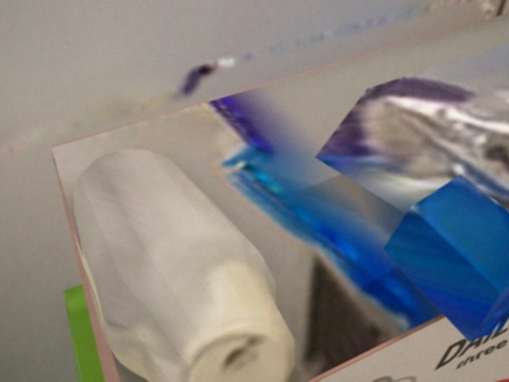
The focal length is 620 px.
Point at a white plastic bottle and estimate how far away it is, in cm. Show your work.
Pixel: (155, 225)
Edge pixels: (91, 290), (220, 210)
Size in pixels = sqrt((220 - 91)^2 + (290 - 210)^2) = 152 px
Actual size ≈ 3.4 cm
Distance = focal length * actual size / size in pixels = 620 * 3.4 / 152 = 13.9 cm
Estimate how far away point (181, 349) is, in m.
0.115
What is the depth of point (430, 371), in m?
0.181
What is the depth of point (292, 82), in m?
0.222
